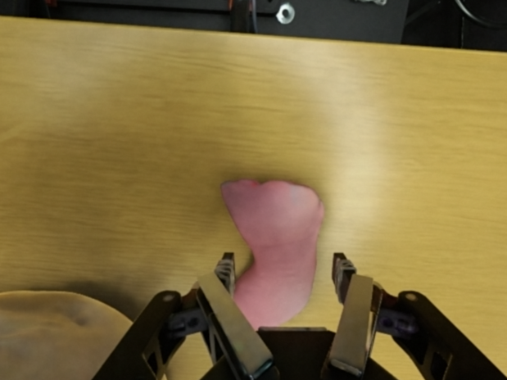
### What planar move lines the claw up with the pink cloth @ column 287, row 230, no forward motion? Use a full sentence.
The planar move that aligns the end effector with the pink cloth is 0.2 in right and 0.7 in up.

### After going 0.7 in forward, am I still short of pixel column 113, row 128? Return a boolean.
True

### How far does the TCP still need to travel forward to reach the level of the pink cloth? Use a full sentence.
In the gripper's forward direction, the gap from the tips to the pink cloth measures 0.5 in.

